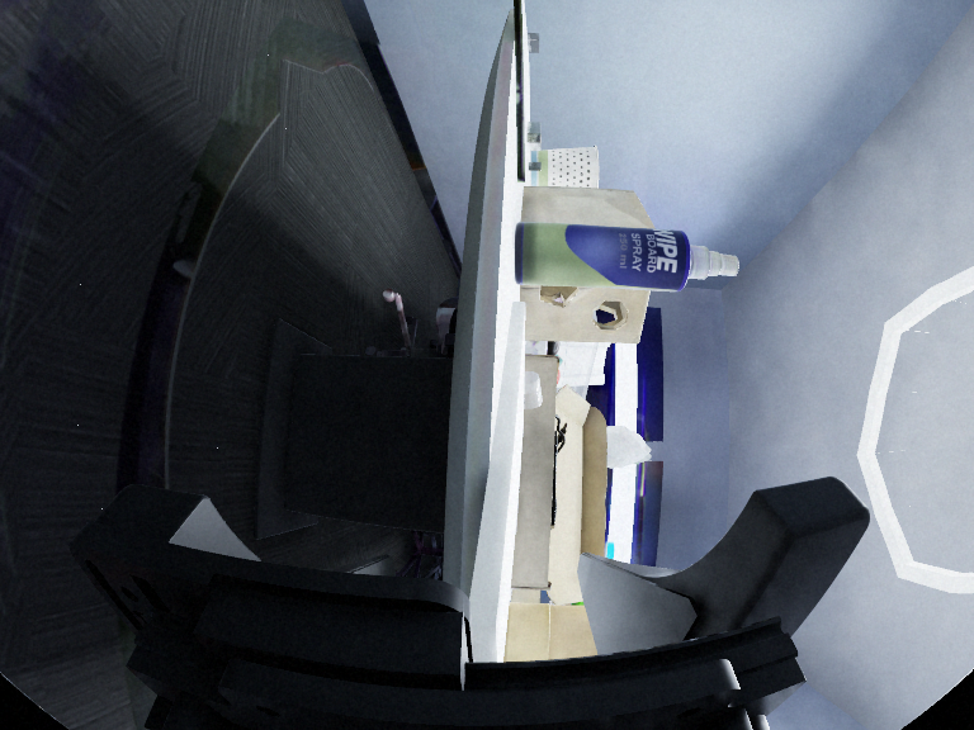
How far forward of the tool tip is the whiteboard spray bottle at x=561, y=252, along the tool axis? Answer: 0.204 m.
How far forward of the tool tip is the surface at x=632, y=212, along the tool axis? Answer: 0.355 m.
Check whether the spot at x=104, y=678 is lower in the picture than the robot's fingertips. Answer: Yes.
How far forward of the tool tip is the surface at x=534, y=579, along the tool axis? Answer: 0.157 m.
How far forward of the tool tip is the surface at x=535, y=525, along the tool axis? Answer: 0.199 m.
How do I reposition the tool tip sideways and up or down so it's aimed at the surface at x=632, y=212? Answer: Right: 0.162 m and up: 0.112 m.
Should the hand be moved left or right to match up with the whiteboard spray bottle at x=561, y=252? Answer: Right.
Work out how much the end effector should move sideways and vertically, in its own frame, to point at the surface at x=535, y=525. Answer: Right: 0.050 m and down: 0.179 m.
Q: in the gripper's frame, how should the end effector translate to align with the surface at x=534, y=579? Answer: Right: 0.048 m and down: 0.216 m.
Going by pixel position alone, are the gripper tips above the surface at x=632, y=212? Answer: No.
